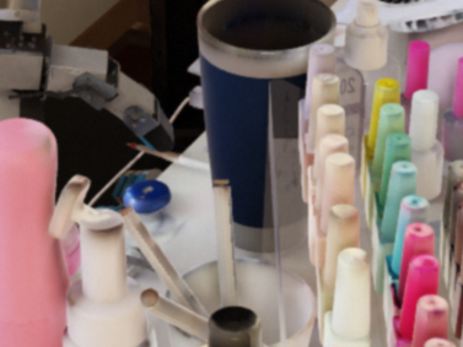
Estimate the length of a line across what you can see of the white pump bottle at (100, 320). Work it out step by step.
Physical span ≈ 4.5 cm
Edge pixels: (66, 325), (147, 315)
Span in pixels = √((147 - 66)² + (325 - 315)²) = 82 px
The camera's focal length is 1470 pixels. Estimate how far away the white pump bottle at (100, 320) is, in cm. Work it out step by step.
Depth = focal length · physical span / span in pixels = 1470 · 4.5 / 82 = 80.7 cm
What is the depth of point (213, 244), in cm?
103.1
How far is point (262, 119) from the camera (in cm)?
95.2
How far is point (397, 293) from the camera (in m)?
0.790
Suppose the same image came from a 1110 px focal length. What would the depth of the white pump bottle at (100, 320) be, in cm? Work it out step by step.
Depth = focal length · physical span / span in pixels = 1110 · 4.5 / 82 = 60.9 cm
